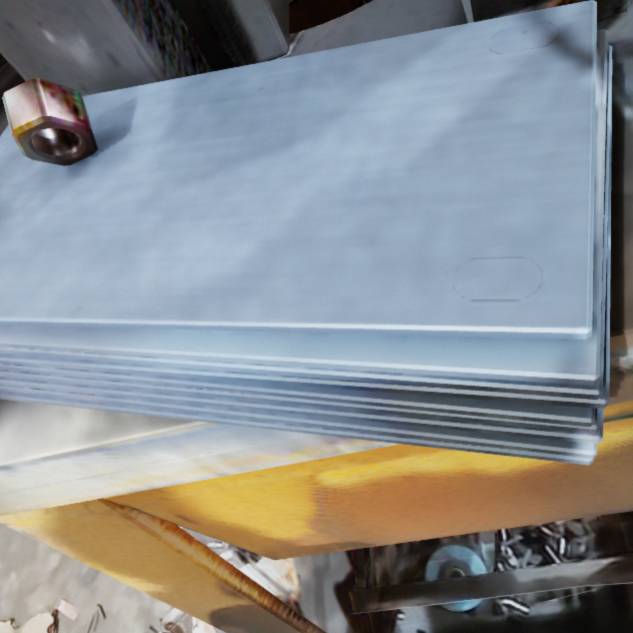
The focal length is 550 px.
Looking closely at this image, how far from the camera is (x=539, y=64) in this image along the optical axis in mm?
128

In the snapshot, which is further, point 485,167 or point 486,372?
point 485,167

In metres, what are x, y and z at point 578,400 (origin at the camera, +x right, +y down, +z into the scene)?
(0.046, 0.015, 0.095)

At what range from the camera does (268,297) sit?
0.120 metres

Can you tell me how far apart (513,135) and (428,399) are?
0.060m

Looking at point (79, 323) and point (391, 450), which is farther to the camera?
point (391, 450)

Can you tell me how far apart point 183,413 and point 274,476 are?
0.185 m

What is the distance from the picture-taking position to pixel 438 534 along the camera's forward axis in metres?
0.459

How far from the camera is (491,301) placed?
0.099 m

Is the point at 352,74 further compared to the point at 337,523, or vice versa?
the point at 337,523

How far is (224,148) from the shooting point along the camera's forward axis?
0.157 m

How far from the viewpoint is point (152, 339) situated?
0.433ft

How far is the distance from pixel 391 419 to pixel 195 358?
46mm

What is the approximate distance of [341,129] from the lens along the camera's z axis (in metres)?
0.142

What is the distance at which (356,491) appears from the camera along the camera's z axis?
13.82 inches

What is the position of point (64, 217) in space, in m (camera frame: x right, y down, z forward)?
(-0.073, -0.029, 0.168)

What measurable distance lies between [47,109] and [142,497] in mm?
246
